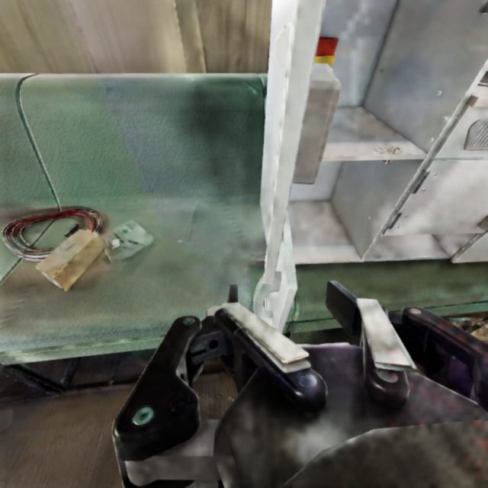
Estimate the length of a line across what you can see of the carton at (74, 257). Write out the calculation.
Actual span ≈ 9.2 cm
Endpoints: (61, 244), (85, 269)
Apparent span = sqrt((85 - 61)^2 + (269 - 244)^2) = 35 px
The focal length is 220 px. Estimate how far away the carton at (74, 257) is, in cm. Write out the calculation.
Depth = focal length * actual span / apparent span = 220 * 9.2 / 35 = 57.8 cm
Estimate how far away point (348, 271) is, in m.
0.60
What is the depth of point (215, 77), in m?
0.74
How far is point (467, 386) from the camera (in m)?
0.09
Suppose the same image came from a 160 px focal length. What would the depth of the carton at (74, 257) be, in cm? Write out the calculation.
Depth = focal length * actual span / apparent span = 160 * 9.2 / 35 = 42.1 cm
